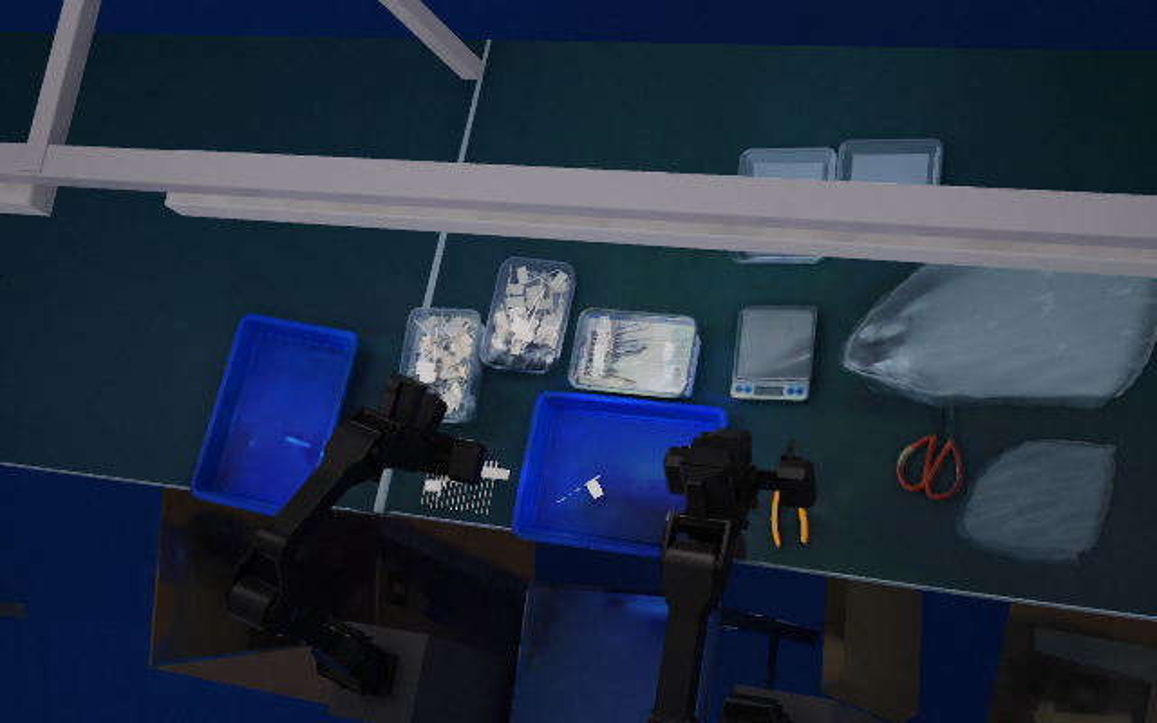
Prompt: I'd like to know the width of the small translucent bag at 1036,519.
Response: approximately 0.6 feet

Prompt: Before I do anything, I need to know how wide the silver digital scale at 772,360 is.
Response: approximately 0.4 feet

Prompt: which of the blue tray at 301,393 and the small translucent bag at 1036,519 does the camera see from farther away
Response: the blue tray

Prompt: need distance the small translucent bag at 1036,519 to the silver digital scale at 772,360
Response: approximately 1.4 feet

